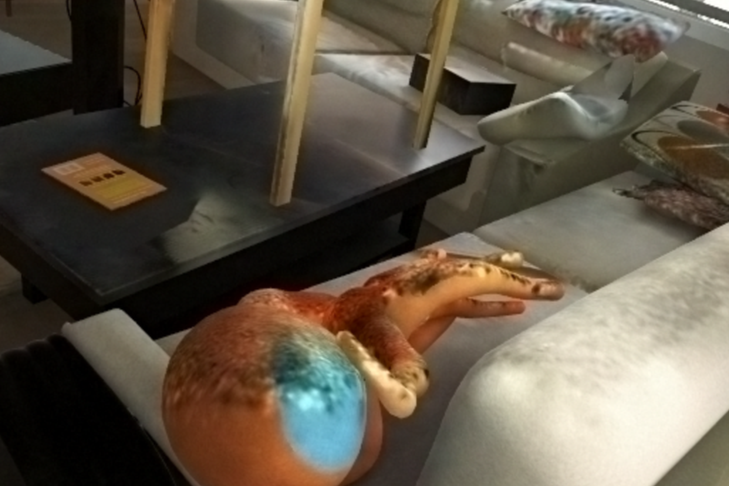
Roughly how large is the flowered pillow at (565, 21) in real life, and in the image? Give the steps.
True span ~ 66.9 cm
Endpoints: (504, 10), (674, 42)
Apparent span = sqrt((674 - 504)**2 + (42 - 10)**2) = 173 px
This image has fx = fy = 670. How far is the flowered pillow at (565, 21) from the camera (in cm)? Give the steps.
Depth = focal length * true span / apparent span = 670 * 66.9 / 173 = 259.1 cm
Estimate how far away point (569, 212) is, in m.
1.796
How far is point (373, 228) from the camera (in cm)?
199.7
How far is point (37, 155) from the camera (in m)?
1.356
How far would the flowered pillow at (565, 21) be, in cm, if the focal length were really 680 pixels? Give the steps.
Depth = focal length * true span / apparent span = 680 * 66.9 / 173 = 263.0 cm
